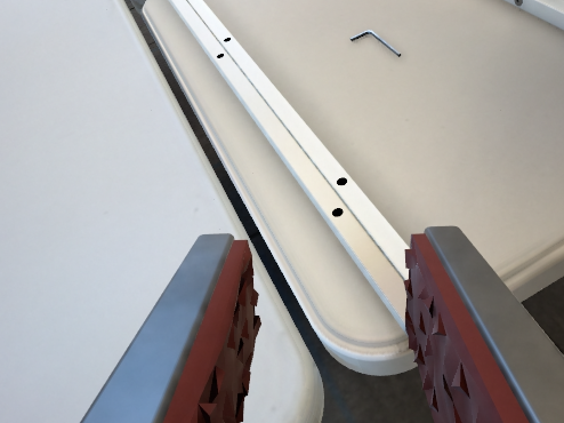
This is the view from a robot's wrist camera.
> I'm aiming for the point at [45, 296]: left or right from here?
Left
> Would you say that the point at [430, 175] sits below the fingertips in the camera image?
No
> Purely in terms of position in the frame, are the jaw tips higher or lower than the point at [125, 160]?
Lower
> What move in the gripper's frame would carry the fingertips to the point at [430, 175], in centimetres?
Right by 8.2 cm; down by 6.1 cm; forward by 26.7 cm
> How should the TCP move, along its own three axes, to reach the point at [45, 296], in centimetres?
Left by 20.5 cm; down by 14.7 cm; forward by 24.7 cm
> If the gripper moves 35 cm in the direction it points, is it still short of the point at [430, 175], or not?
No
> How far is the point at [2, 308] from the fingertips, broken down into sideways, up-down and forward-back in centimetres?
Left by 23.7 cm; down by 15.5 cm; forward by 24.6 cm
